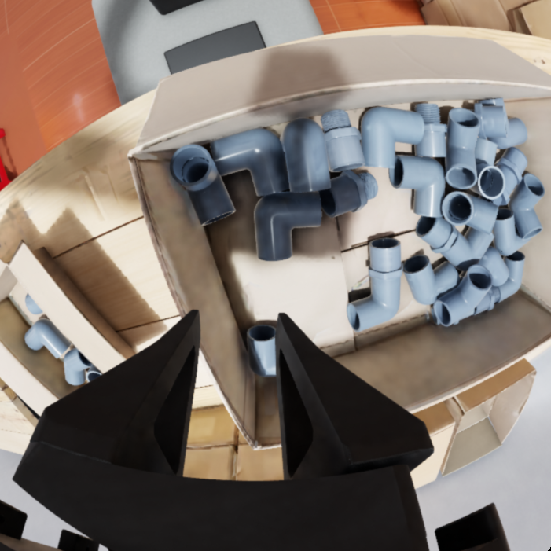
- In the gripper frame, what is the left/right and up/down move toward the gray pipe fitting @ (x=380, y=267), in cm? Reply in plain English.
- The in-plane displacement from the gripper axis to the gray pipe fitting @ (x=380, y=267) amounts to 10.7 cm to the right and 2.6 cm down.
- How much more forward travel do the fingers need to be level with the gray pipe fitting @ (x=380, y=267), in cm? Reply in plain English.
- It's 8.8 cm.
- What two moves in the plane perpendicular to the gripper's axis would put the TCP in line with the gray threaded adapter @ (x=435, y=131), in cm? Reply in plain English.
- Jog 13.9 cm to the right and 8.1 cm up.
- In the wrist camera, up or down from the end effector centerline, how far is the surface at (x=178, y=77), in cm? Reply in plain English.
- The surface at (x=178, y=77) is 10.8 cm up.
